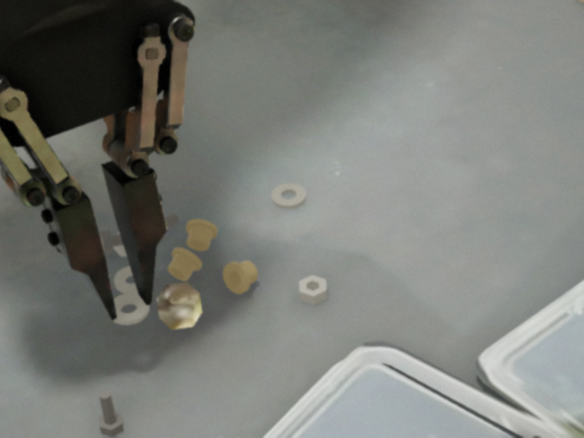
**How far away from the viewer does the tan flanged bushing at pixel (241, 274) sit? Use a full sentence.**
In camera coordinates, the tan flanged bushing at pixel (241, 274) has a depth of 595 millimetres.

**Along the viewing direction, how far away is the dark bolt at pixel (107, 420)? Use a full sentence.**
The dark bolt at pixel (107, 420) sits 544 millimetres from the camera.

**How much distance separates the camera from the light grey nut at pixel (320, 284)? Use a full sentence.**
The light grey nut at pixel (320, 284) has a depth from the camera of 596 millimetres.

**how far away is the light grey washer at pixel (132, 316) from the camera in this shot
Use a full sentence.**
The light grey washer at pixel (132, 316) sits 551 millimetres from the camera.

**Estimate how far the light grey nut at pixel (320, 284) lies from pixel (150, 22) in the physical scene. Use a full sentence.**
A string stretched from pixel (150, 22) to the light grey nut at pixel (320, 284) would measure 152 millimetres.

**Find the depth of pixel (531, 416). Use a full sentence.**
Pixel (531, 416) lies at roughly 536 millimetres from the camera.

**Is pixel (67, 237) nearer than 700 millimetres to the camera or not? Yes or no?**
yes

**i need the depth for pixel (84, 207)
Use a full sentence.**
The image puts pixel (84, 207) at a depth of 516 millimetres.

